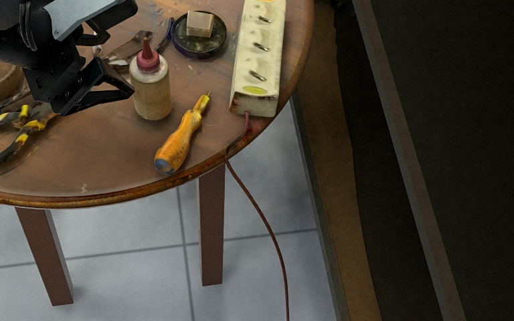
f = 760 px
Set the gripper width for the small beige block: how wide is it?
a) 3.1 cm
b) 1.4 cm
a
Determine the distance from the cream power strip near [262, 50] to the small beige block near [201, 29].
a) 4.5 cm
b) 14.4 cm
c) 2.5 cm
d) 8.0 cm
d
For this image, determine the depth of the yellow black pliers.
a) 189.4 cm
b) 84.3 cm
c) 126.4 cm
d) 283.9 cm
b
